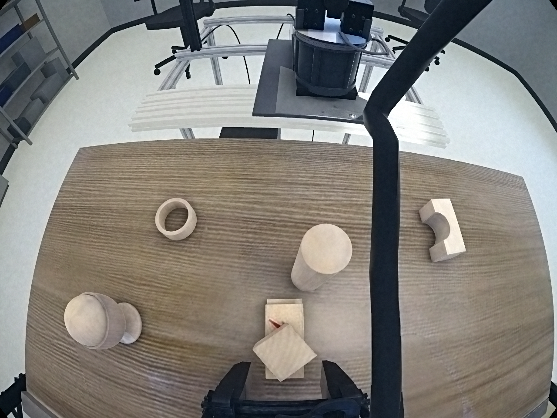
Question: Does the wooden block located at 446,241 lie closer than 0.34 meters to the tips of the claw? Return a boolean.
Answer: True

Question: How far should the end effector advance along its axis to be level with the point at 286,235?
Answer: 0.070 meters

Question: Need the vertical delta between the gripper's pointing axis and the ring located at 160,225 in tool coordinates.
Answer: 0.113 meters up

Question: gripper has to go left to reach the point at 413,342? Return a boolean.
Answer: False

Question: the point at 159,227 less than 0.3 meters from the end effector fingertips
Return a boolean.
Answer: True

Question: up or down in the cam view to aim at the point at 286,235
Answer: Up

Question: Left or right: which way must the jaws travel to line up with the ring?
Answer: Left

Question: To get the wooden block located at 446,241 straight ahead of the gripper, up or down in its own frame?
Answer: Up

